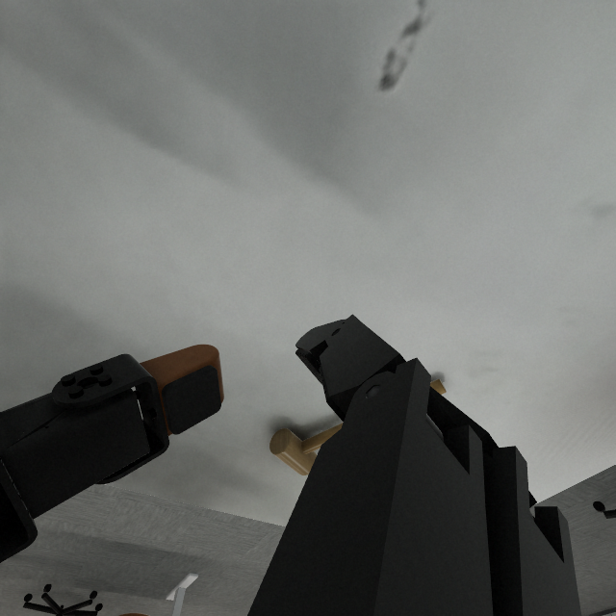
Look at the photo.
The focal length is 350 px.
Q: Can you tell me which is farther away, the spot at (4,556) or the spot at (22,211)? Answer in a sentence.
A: Comparing the spot at (4,556) with the spot at (22,211), the object at greater depth is the spot at (22,211).
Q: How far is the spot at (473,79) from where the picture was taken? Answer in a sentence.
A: The camera's distance to the spot at (473,79) comes out to 0.161 metres.
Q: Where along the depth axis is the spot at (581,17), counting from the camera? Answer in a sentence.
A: The z-distance from the camera to the spot at (581,17) is 0.148 metres.
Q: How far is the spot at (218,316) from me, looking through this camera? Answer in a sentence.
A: The z-distance from the camera to the spot at (218,316) is 0.241 metres.
